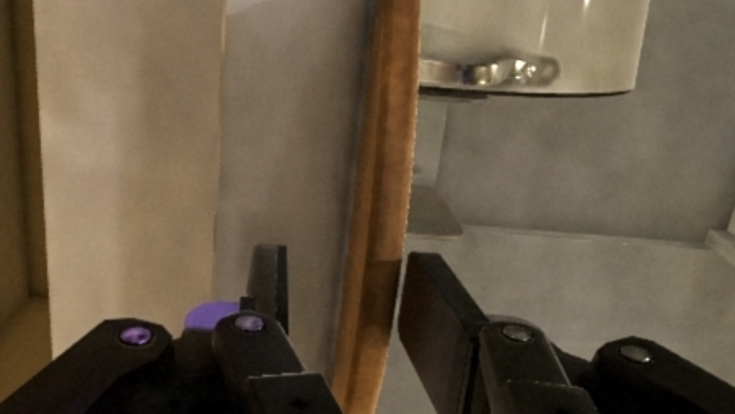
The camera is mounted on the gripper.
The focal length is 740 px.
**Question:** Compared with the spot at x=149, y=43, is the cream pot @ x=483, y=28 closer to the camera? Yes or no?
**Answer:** No.

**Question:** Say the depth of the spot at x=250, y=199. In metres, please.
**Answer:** ~0.194 metres.

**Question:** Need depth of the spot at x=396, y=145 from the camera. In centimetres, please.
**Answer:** ~16.4 centimetres.

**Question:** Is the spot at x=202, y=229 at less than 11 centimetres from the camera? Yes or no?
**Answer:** No.

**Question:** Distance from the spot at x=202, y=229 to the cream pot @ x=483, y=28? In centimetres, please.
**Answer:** ~35.8 centimetres.

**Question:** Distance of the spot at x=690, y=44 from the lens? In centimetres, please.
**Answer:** ~87.1 centimetres.

